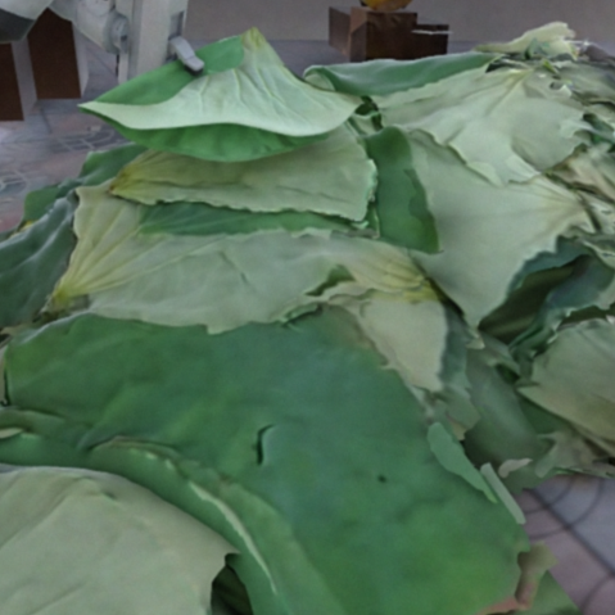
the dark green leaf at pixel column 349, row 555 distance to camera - 52.3 cm.
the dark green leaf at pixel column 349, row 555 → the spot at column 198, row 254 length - 36.8 cm.
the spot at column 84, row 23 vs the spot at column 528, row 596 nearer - The spot at column 528, row 596.
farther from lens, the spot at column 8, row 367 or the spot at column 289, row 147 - The spot at column 289, row 147.
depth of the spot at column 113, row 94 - 78.9 cm.
